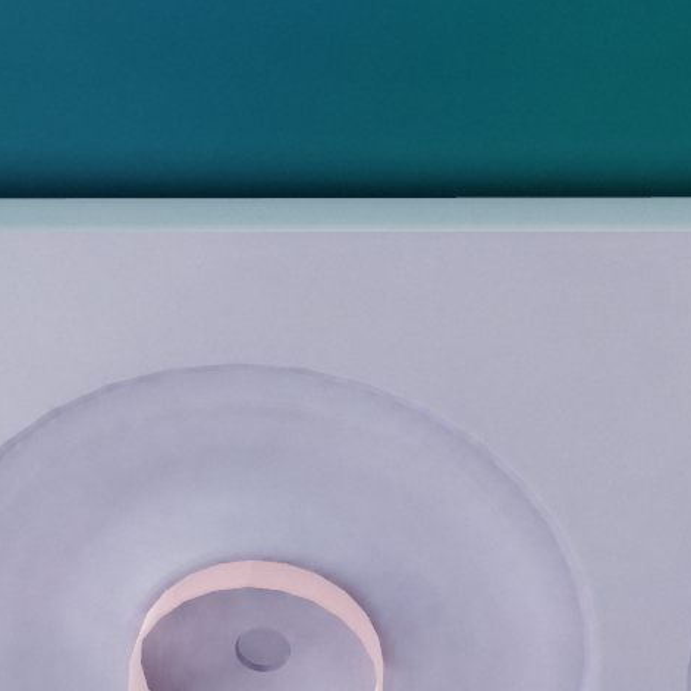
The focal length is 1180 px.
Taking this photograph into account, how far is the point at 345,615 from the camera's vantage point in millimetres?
91

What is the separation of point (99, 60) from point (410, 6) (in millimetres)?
22

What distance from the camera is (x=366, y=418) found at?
88 millimetres

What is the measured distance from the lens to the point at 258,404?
8.8 centimetres

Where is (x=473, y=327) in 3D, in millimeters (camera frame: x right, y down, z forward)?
(9, -1, 83)

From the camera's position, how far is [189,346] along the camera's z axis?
0.279ft

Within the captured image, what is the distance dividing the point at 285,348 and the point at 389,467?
1.3 centimetres

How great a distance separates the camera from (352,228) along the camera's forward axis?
0.266 ft

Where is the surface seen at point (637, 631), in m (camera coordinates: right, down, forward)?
(0.023, 0.023, 0.093)

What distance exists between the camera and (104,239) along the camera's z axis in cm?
8.2

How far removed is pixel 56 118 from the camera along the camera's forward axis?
0.288 ft

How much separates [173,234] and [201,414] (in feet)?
0.048

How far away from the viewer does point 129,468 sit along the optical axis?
3.62 inches

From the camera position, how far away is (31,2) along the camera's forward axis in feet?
0.278

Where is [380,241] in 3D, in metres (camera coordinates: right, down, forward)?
(0.002, -0.007, 0.081)
